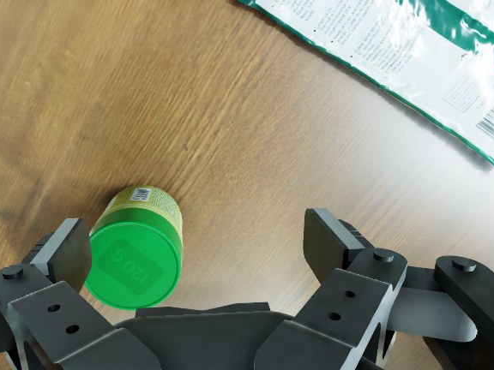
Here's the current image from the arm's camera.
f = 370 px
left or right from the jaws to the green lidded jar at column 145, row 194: left
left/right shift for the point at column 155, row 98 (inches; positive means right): -1
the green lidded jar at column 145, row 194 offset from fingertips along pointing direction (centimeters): 13
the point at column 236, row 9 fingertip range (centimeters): 19
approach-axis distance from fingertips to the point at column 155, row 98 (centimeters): 16
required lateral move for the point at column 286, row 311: right
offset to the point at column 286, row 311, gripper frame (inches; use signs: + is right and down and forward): [4, 6, 6]
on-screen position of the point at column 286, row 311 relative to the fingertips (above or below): below
